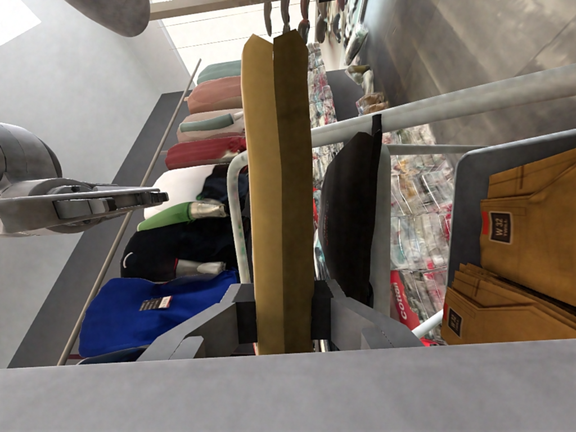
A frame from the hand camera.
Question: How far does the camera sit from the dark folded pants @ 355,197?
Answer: The camera is separated from the dark folded pants @ 355,197 by 168 millimeters.

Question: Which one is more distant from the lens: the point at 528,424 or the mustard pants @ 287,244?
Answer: In terms of distance to the camera, between the point at 528,424 and the mustard pants @ 287,244 the larger belongs to the mustard pants @ 287,244.

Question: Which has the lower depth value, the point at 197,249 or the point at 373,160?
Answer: Comparing how far the point at 197,249 and the point at 373,160 are from the camera, the nearer is the point at 373,160.

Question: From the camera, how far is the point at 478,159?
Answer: Looking through the camera, the point at 478,159 is about 297 millimeters away.

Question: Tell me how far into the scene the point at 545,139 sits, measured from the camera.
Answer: Seen from the camera, the point at 545,139 lies at a depth of 217 millimeters.

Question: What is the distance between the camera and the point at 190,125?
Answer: From where the picture was taken, the point at 190,125 is about 1362 millimeters away.

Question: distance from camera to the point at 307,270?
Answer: Measured from the camera, the point at 307,270 is 59 millimeters away.

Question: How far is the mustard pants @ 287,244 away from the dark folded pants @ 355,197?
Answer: Measured point to point, the mustard pants @ 287,244 and the dark folded pants @ 355,197 are 135 millimeters apart.

